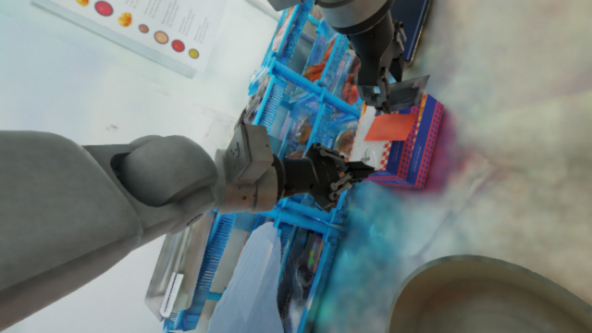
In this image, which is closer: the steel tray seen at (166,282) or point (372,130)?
Point (372,130).
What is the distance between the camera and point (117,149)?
Around 0.203 m.
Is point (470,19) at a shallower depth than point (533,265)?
No.
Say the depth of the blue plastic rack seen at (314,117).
Around 0.672 m.
